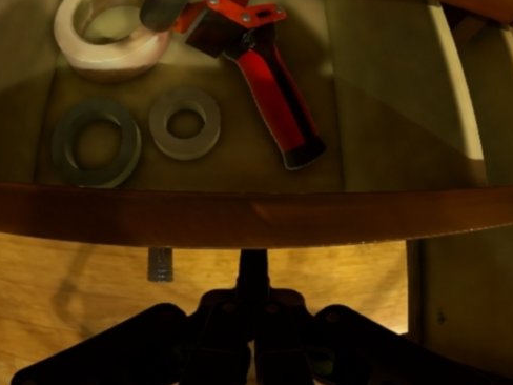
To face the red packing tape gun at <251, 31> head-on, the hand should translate 0.5 centimetres to the left and 11.1 centimetres up.
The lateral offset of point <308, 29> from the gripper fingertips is 5.1 centimetres to the right.
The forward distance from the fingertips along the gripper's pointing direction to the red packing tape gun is 13.9 centimetres.
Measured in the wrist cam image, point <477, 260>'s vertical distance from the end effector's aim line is 3.8 centimetres down.
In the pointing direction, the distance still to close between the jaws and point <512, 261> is 1.1 centimetres.
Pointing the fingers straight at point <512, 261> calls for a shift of 15.9 centimetres to the right and 2.3 centimetres down.
